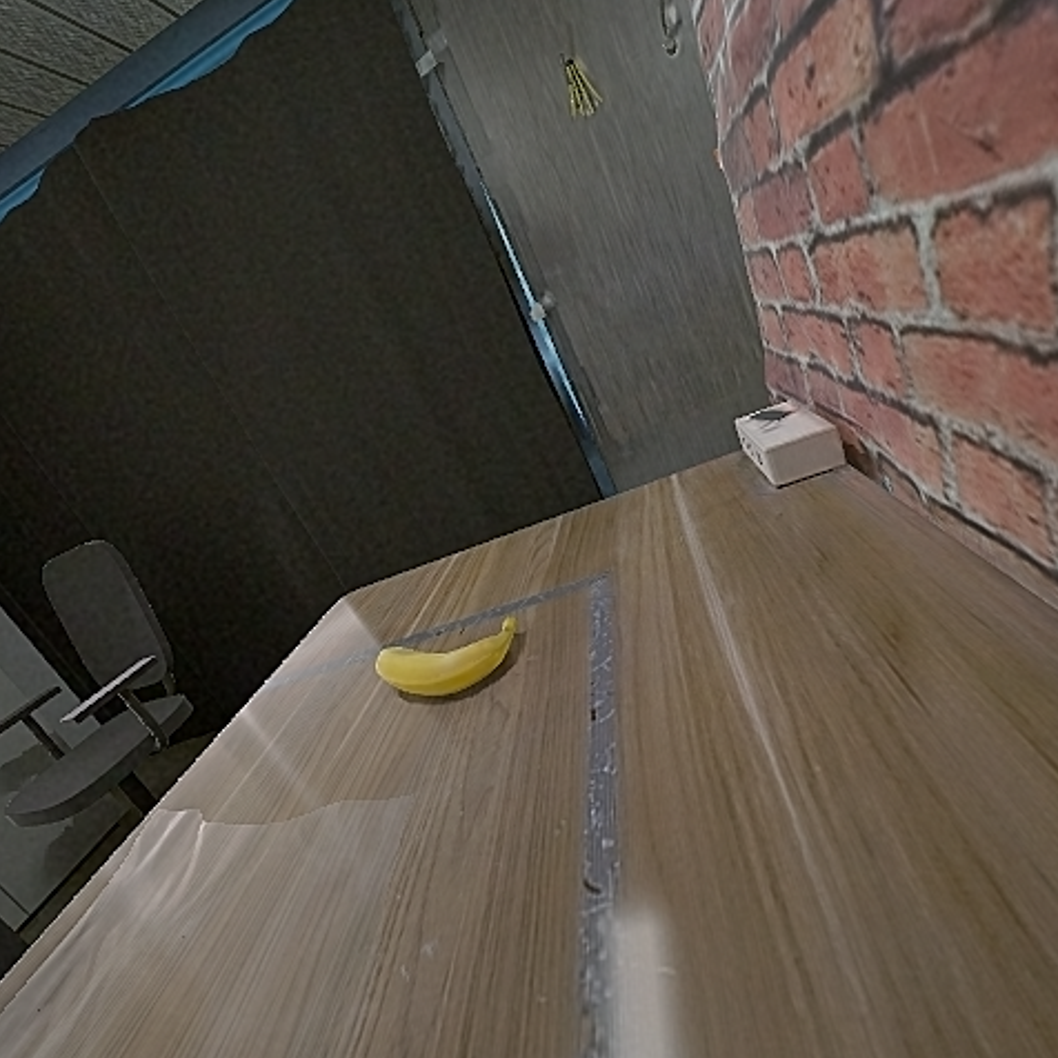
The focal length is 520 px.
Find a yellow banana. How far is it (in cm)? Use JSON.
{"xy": [447, 676], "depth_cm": 44.3}
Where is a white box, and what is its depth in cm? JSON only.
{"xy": [779, 445], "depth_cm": 52.6}
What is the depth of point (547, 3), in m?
1.516
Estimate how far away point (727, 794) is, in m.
0.268
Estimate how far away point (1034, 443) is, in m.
0.274
